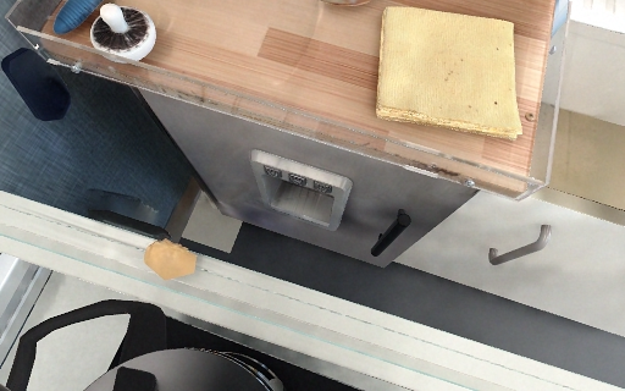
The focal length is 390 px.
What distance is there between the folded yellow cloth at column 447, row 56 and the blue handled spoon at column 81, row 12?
11.2 in
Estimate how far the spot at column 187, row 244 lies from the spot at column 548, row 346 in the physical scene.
28.3 in
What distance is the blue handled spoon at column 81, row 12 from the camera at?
11.8 in
